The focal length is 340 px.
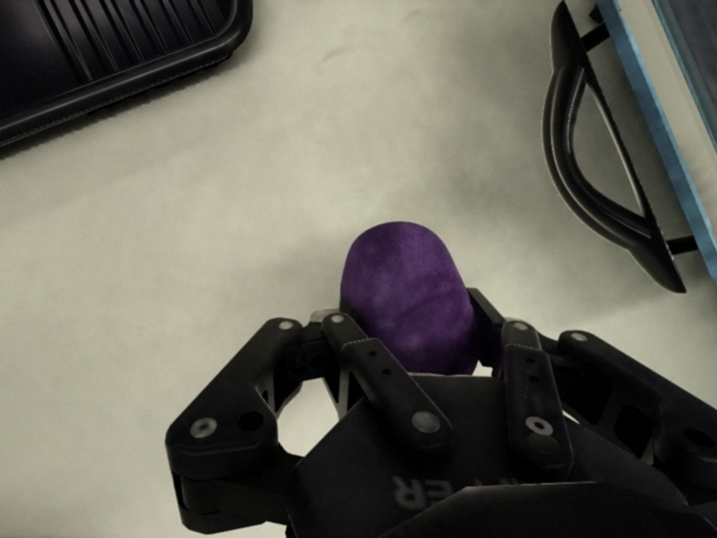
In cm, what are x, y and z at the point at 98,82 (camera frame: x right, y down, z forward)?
(-15.1, -10.8, 19.3)

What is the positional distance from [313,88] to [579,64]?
0.163m

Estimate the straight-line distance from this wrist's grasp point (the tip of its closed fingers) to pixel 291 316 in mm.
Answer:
90

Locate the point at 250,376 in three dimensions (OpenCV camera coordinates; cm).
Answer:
(-2.9, 2.9, 9.0)

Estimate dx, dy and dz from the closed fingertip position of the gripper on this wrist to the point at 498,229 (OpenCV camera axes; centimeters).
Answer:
(7.8, -4.5, 7.6)

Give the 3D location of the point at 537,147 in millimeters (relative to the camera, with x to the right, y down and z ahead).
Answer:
(135, -92, 260)

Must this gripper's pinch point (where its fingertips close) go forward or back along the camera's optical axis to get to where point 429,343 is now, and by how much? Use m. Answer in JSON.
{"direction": "back", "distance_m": 0.048}

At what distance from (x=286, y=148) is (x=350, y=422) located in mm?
203

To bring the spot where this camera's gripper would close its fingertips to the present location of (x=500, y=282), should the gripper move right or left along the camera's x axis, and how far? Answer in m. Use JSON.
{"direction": "right", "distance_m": 0.079}

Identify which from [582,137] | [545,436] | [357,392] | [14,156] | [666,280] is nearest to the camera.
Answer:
[545,436]

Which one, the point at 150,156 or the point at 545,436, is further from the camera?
the point at 150,156

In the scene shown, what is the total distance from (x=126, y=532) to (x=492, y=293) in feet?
0.937

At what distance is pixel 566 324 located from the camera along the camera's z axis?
0.829 ft

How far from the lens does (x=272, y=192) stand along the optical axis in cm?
23.3

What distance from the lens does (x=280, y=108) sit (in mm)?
238

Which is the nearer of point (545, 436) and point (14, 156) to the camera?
point (545, 436)

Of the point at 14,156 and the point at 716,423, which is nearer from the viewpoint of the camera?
the point at 716,423

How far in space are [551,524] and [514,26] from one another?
328mm

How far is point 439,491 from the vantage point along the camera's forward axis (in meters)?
0.066

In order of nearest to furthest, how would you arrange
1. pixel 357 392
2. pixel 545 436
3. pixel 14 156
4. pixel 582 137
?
pixel 545 436 → pixel 357 392 → pixel 14 156 → pixel 582 137

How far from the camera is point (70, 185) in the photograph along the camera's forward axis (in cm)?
21.7

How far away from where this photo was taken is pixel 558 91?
15.7 centimetres

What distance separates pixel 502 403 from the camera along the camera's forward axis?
3.58 inches

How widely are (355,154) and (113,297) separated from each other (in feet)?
0.619

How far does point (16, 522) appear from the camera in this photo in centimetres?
20.0

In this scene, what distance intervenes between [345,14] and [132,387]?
298 millimetres

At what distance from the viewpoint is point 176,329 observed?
0.219 metres
